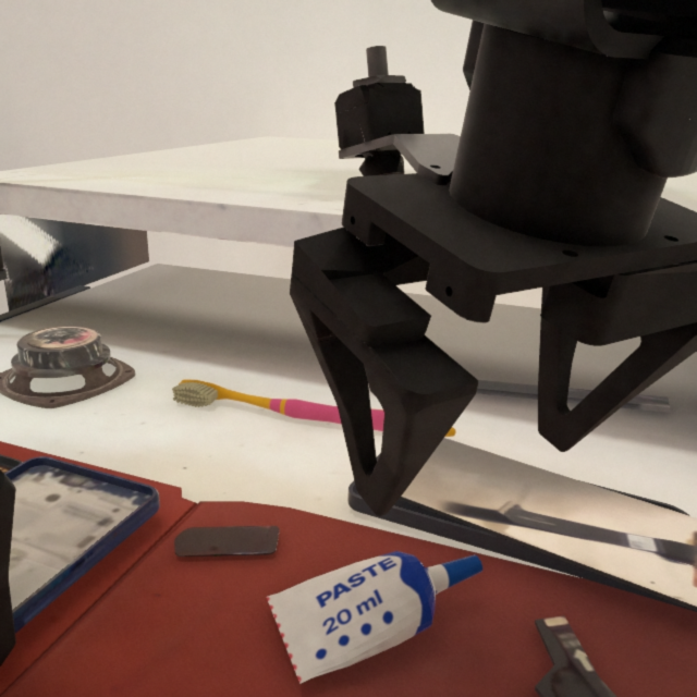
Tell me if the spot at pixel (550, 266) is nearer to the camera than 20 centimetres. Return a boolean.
true
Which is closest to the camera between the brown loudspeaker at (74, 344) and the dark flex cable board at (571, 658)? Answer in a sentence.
Between the dark flex cable board at (571, 658) and the brown loudspeaker at (74, 344), the nearer to the camera turns out to be the dark flex cable board.
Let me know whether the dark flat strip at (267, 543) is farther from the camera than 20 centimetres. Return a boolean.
true
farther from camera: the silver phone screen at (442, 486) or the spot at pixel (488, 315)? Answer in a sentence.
Comparing the silver phone screen at (442, 486) with the spot at pixel (488, 315), the object at greater depth is the silver phone screen at (442, 486).
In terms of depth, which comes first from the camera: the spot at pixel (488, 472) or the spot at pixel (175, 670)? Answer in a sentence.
Comparing the spot at pixel (488, 472) and the spot at pixel (175, 670), the smaller distance from the camera belongs to the spot at pixel (175, 670).
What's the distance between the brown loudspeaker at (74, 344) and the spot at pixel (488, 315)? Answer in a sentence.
The brown loudspeaker at (74, 344) and the spot at pixel (488, 315) sit about 35.2 centimetres from each other.
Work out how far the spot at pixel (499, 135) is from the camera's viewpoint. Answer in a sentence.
The z-distance from the camera to the spot at pixel (499, 135) is 17.0 centimetres.
